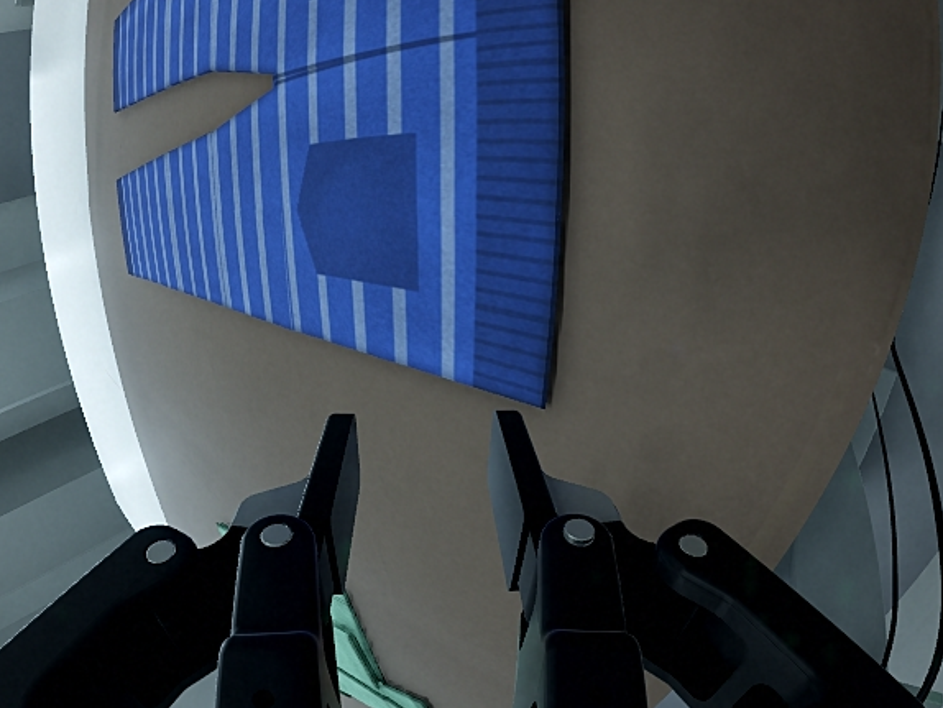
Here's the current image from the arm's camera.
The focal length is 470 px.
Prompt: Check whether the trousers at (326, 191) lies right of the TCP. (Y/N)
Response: N

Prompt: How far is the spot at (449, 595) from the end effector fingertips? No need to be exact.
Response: Around 8 inches, I'd say.

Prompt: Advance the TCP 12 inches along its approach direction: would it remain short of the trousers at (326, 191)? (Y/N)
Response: N

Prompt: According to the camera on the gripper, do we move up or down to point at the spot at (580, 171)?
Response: Nudge it up.

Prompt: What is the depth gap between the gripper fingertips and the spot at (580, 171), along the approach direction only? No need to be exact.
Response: Around 2 inches to go.

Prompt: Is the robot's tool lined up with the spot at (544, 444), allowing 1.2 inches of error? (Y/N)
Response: N

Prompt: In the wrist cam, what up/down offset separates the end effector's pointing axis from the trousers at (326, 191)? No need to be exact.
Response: Go 2 inches up.

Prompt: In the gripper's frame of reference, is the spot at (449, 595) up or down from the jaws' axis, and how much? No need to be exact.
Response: It's 7 inches down.

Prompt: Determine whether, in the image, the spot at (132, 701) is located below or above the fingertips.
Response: In the image, the spot at (132, 701) is below the fingertips.

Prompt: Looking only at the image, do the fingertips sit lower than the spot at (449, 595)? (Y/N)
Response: N.

